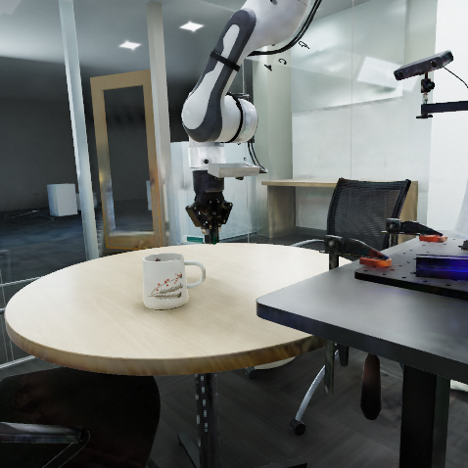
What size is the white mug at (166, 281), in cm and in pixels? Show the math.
True size ≈ 13.2 cm
Edge pixels: (142, 282), (204, 280)
Size in pixels = sqrt((204 - 142)^2 + (282 - 280)^2) = 62 px
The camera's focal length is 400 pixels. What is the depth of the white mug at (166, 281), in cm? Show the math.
Distance = focal length * true size / size in pixels = 400 * 13.2 / 62 = 85.2 cm
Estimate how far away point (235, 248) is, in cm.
144.2
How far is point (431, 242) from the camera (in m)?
0.69
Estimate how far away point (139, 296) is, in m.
0.95
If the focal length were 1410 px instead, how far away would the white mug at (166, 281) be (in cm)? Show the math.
Distance = focal length * true size / size in pixels = 1410 * 13.2 / 62 = 300.2 cm
